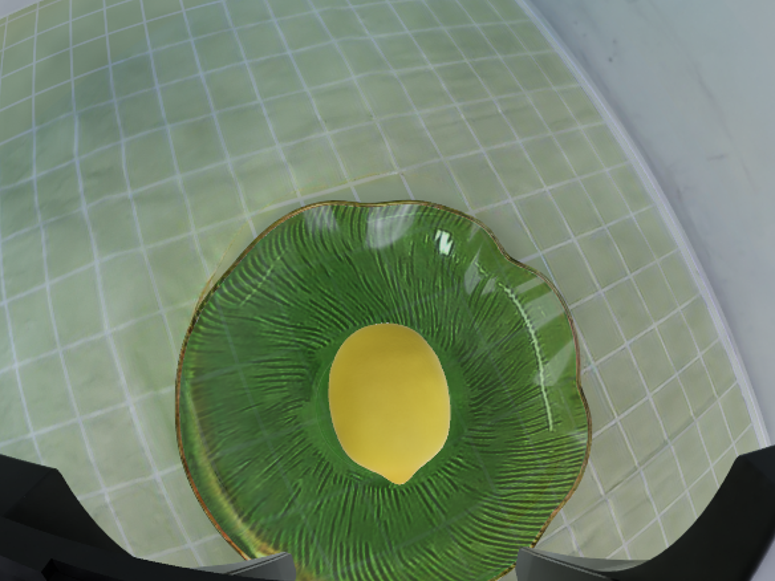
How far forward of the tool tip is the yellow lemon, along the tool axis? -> Looks like 8.0 cm.
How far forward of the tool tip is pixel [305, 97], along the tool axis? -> Looks like 24.5 cm.
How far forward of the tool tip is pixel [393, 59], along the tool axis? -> Looks like 28.4 cm.
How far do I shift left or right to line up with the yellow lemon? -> Something like 1.6 cm left.
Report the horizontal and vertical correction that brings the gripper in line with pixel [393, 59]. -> About 0.8 cm left and 20.5 cm up.
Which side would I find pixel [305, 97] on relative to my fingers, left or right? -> For pixel [305, 97], it's left.
